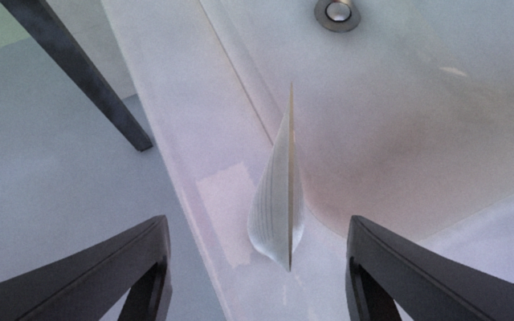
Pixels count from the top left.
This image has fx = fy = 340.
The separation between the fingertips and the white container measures 0.014 m.
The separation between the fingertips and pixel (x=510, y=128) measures 0.342 m.
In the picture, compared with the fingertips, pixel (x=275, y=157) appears higher.
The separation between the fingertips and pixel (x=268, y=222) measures 0.013 m.
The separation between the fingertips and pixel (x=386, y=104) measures 0.328 m.
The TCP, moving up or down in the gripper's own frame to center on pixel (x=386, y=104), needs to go 0.042 m down.
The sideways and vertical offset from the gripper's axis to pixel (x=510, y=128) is 0.246 m right and 0.050 m down.
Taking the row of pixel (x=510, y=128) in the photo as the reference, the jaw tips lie below it.
